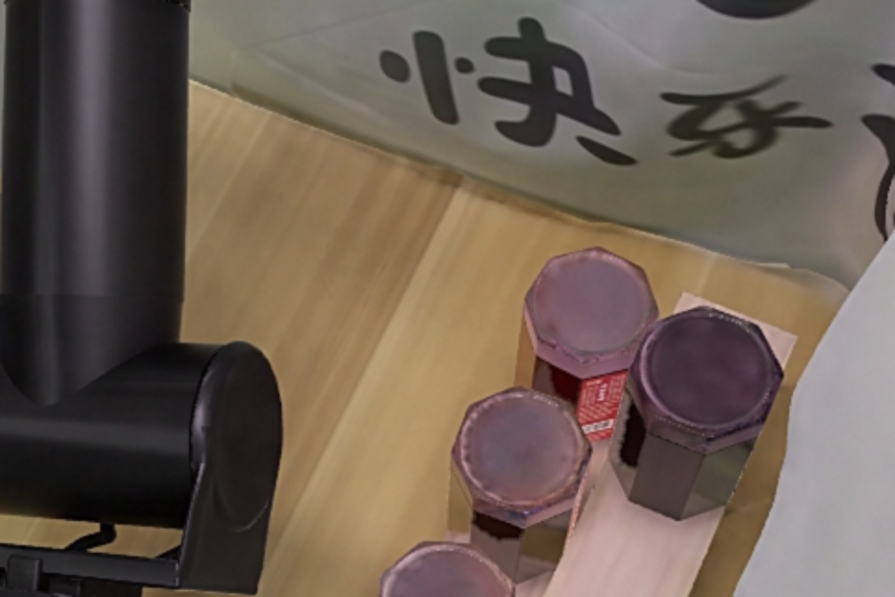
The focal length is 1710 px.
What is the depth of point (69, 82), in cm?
66.8
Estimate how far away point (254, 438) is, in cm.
68.5
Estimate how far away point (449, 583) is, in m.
0.823
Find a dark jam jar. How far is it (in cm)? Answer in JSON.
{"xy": [655, 458], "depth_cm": 83.0}
